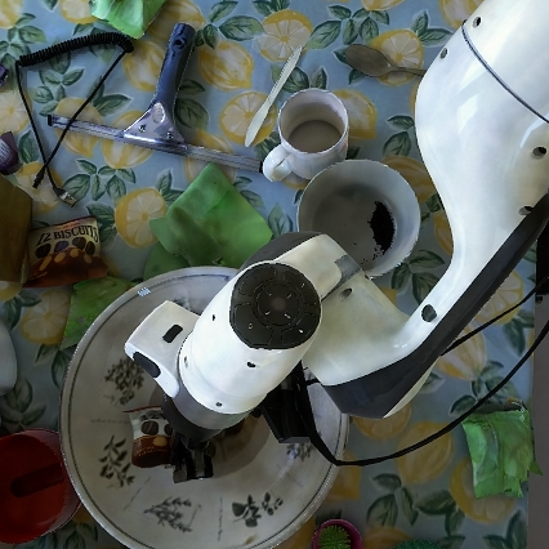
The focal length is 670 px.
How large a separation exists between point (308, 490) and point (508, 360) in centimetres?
28.7

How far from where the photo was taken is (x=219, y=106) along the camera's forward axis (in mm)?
896

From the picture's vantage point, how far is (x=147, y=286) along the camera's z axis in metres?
0.794

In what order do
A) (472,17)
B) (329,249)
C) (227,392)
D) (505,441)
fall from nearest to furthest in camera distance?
(472,17)
(227,392)
(329,249)
(505,441)

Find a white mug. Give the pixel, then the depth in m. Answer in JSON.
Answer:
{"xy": [304, 124], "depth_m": 0.870}

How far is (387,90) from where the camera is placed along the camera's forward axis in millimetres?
880

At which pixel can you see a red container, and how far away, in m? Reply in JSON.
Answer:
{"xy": [26, 462], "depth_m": 0.822}

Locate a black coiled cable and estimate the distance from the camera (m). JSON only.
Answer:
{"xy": [70, 47], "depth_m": 0.915}

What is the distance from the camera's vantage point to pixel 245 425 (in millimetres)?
815

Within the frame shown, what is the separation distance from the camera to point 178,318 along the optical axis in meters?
0.631

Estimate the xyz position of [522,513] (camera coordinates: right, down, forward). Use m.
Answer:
(0.290, 0.279, 0.782)

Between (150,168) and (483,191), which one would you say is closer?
(483,191)

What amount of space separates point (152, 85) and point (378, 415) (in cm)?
56.4

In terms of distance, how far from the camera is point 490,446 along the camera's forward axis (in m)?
0.767

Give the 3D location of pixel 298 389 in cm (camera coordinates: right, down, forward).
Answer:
(2.3, 11.3, 65.9)

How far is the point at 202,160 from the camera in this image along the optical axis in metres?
0.886

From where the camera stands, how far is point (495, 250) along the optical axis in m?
0.472

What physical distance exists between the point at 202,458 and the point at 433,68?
0.435 m

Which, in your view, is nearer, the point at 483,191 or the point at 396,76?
the point at 483,191

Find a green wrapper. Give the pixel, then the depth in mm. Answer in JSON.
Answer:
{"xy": [512, 434], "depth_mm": 780}

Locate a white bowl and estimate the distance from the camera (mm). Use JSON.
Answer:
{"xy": [351, 201], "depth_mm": 854}

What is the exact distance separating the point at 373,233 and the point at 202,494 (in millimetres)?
378
